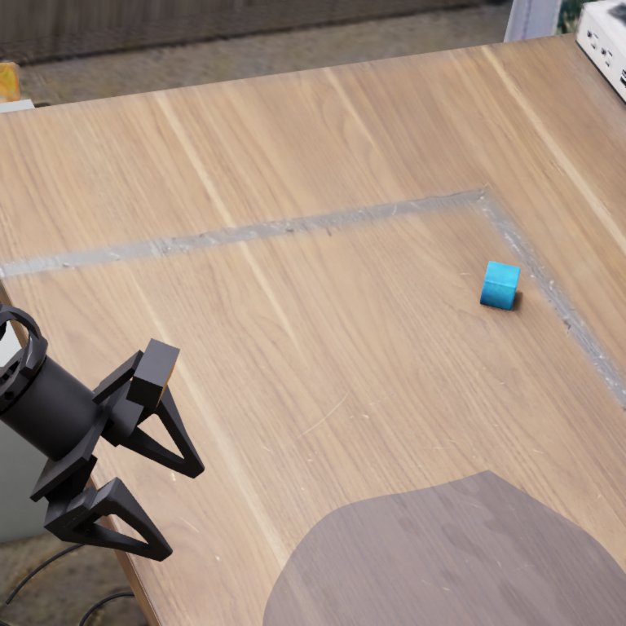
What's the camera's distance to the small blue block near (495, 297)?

221cm

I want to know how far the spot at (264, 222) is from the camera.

227cm

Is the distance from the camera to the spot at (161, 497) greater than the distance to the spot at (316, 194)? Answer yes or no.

no

